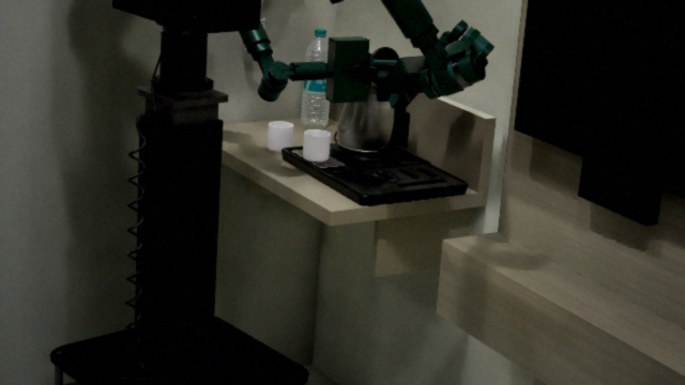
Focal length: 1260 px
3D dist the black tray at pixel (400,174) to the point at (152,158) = 0.64m
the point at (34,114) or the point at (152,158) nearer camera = The point at (152,158)
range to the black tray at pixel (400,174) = 3.06m
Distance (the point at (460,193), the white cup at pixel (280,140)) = 0.52m
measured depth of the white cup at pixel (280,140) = 3.26m
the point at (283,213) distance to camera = 3.69m
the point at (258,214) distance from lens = 3.65m
